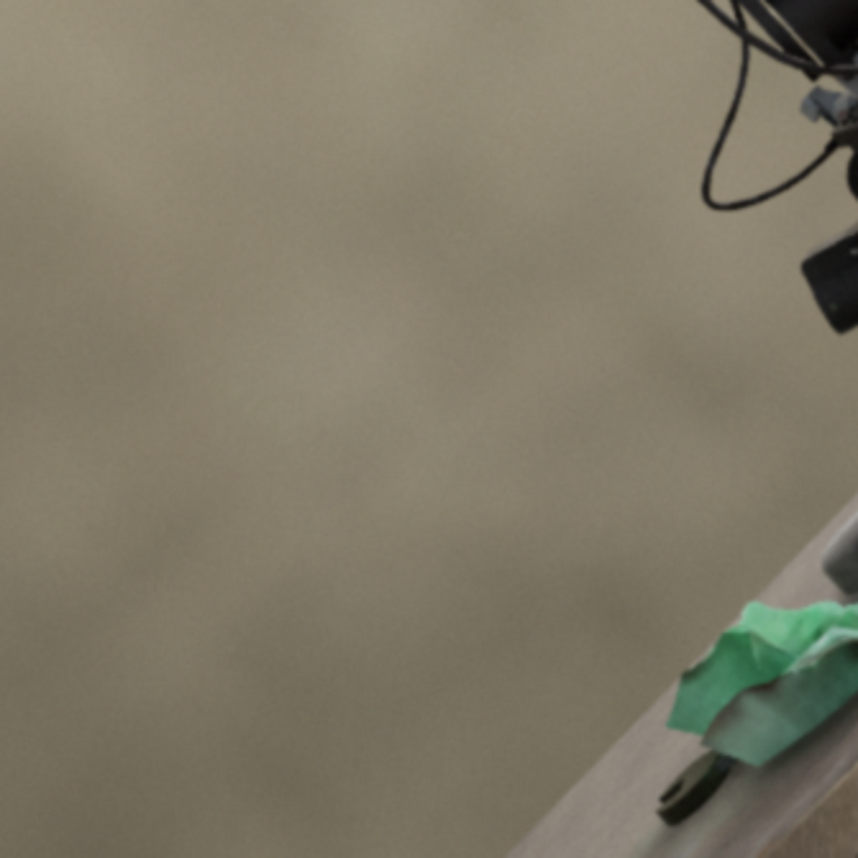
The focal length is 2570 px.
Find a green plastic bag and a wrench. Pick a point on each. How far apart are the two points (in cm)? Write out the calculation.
Green plastic bag: at (815, 667), depth ≈ 181.7 cm
Wrench: at (705, 767), depth ≈ 193.9 cm
Offset in the image plane ≈ 11.6 cm
Depth offset = 193.9 - 181.7 = 12.2 cm
Total distance = sqrt(offset in the image plane^2 + depth offset^2) = sqrt(11.6^2 + 12.2^2) = 16.8 cm
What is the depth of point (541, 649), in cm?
318.7
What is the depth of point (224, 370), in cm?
312.8
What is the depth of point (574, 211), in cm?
326.6
